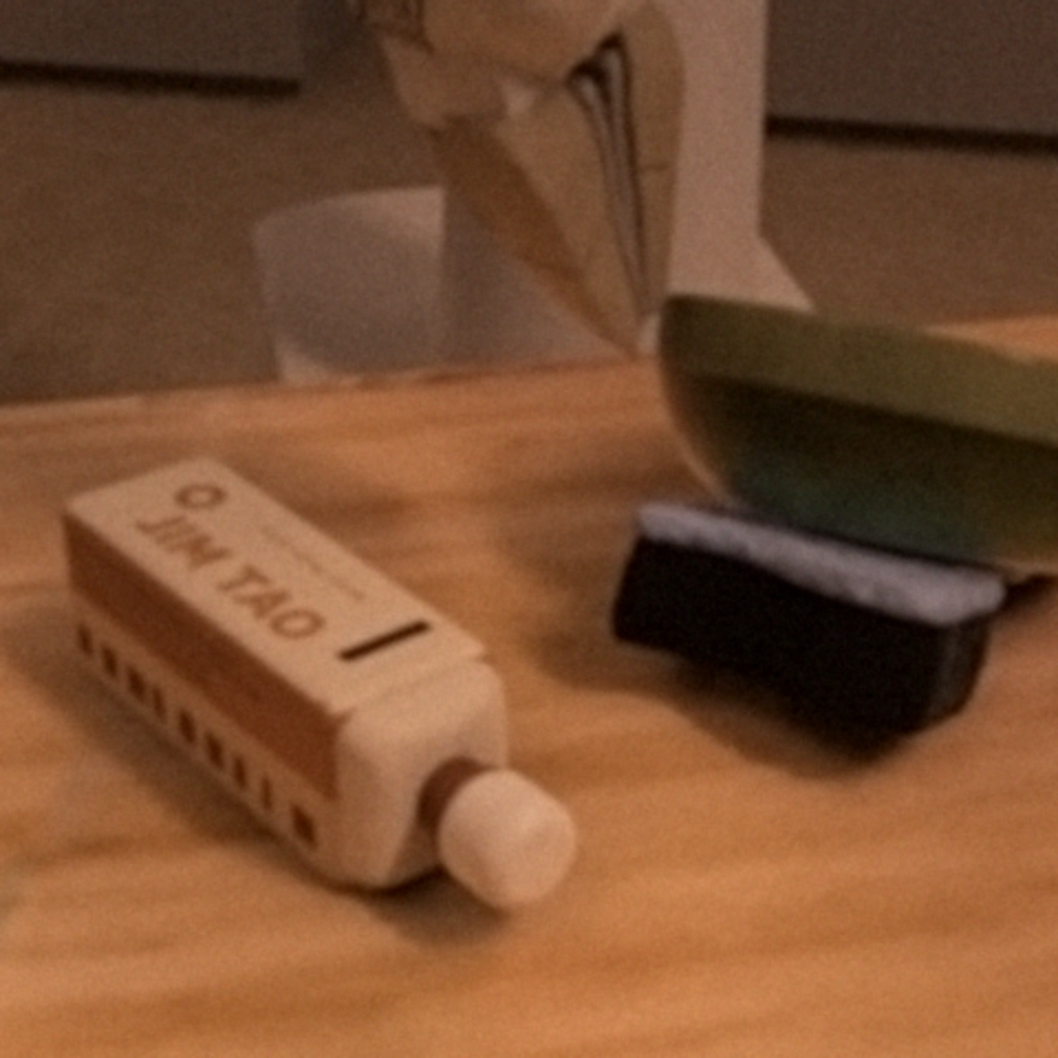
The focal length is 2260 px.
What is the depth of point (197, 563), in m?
0.669
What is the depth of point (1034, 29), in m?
2.414
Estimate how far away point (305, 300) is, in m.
1.412
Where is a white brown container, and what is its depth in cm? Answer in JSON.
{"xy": [322, 761], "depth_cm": 61.5}
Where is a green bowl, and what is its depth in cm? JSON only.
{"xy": [970, 472], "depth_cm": 68.1}
